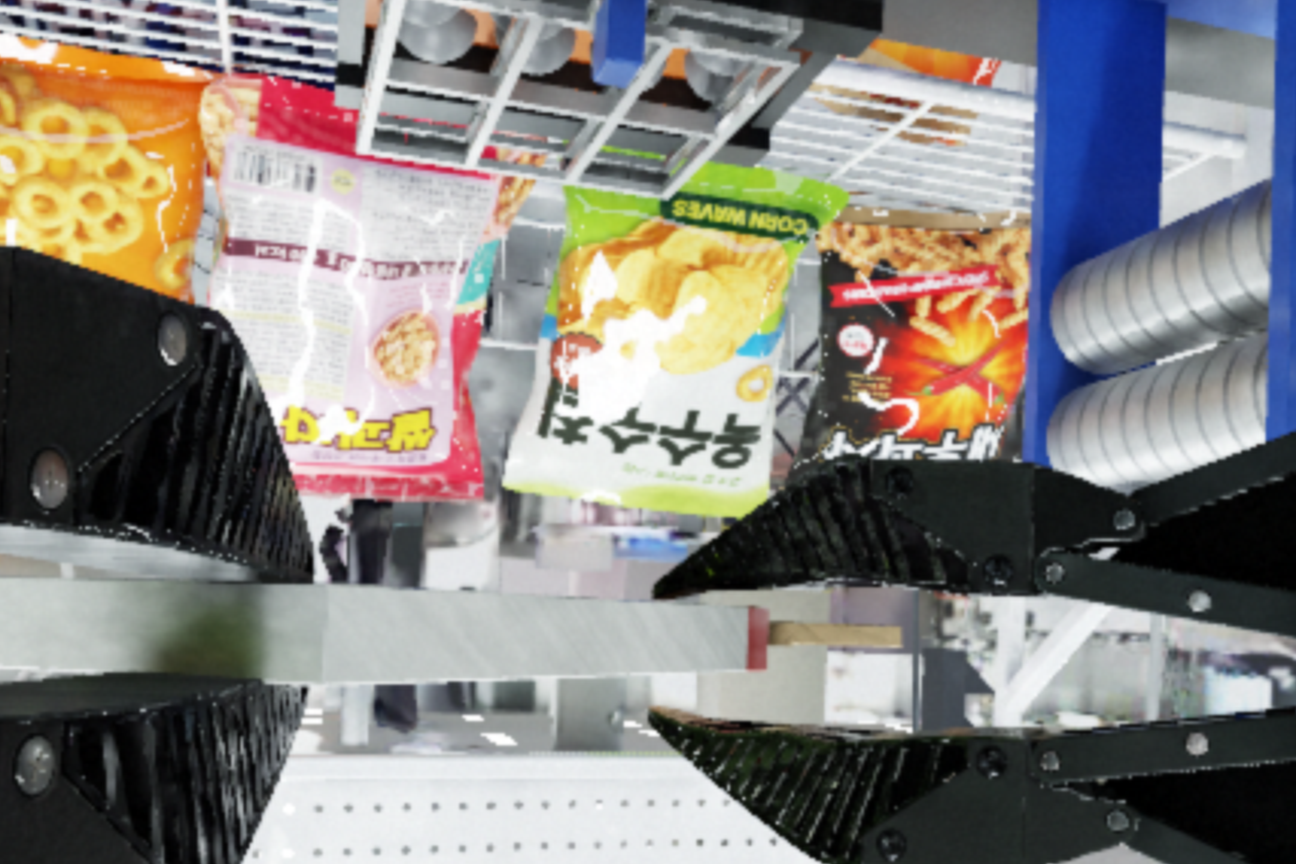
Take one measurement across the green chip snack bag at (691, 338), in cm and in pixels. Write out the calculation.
Physical span ≈ 14.1 cm
Edge pixels: (545, 311), (781, 356)
Apparent span = √((781 − 545)² + (356 − 311)²) = 240 px
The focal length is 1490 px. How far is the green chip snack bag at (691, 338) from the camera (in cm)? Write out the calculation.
Depth = focal length × physical span ÷ apparent span = 1490 × 14.1 ÷ 240 = 87.5 cm
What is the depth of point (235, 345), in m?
0.164
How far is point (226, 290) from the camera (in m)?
0.752
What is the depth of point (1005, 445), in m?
0.960
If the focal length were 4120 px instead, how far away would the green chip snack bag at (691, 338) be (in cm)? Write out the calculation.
Depth = focal length × physical span ÷ apparent span = 4120 × 14.1 ÷ 240 = 242.1 cm
